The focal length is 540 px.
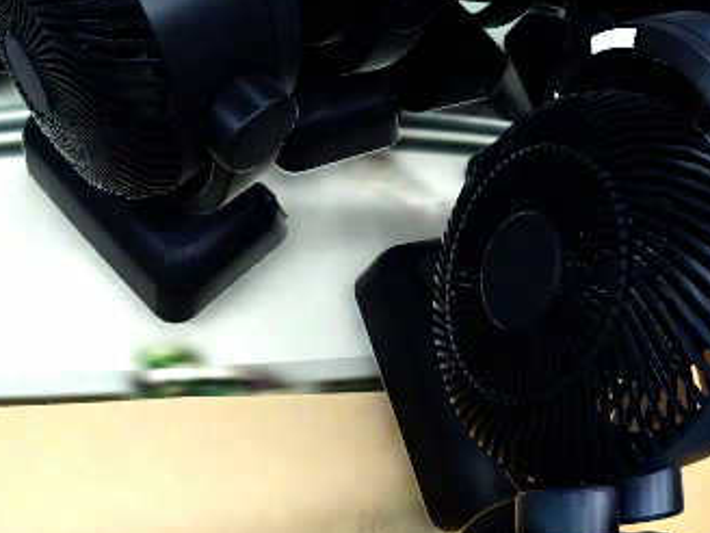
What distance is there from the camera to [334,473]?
1.127ft

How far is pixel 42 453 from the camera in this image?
0.30m

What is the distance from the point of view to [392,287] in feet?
1.16

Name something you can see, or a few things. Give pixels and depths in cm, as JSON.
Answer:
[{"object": "black fan", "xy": [490, 304], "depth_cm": 22.8}]

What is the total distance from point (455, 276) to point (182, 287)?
0.537 feet

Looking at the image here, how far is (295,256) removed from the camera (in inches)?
16.09

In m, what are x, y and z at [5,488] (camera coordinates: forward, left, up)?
(0.279, 0.230, -0.141)

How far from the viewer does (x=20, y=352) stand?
1.057ft

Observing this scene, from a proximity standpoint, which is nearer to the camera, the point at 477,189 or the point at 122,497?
the point at 477,189

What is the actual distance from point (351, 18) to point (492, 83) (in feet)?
0.80

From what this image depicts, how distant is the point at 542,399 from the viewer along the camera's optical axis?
19.2cm

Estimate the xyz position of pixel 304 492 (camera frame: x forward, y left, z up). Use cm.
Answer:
(33.3, 3.3, -14.9)

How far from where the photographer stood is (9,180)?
37.5cm

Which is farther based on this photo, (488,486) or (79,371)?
(79,371)

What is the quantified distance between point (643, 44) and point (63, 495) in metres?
0.45

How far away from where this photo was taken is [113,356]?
340 mm

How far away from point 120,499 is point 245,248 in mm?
184
